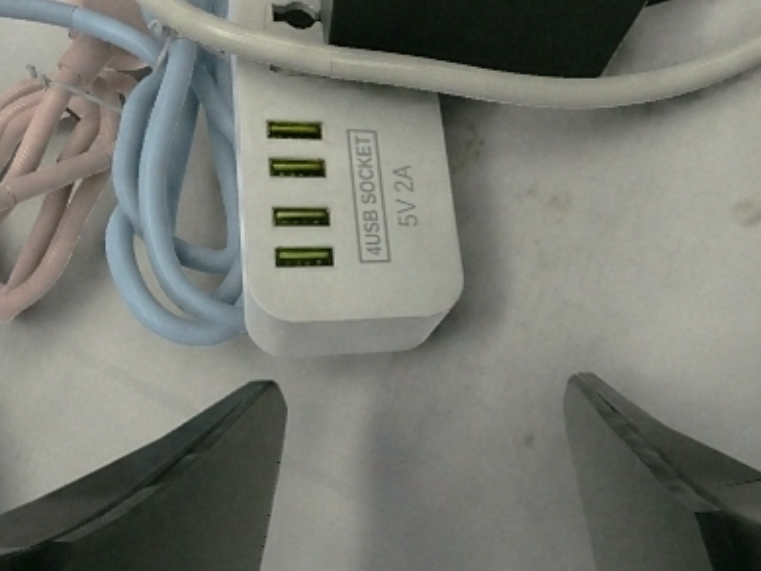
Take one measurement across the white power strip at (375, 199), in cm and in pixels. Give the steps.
Real span ≈ 4.9 cm
Edge pixels: (238, 207), (451, 196)
Span in pixels = √((451 − 238)² + (207 − 196)²) = 213 px
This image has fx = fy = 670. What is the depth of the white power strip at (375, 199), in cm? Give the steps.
Depth = focal length × real span ÷ span in pixels = 670 × 4.9 ÷ 213 = 15.4 cm
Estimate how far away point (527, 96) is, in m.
0.154
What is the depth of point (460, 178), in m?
0.190
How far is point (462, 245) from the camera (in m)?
0.186
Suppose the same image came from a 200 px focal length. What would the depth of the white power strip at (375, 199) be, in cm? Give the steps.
Depth = focal length × real span ÷ span in pixels = 200 × 4.9 ÷ 213 = 4.6 cm
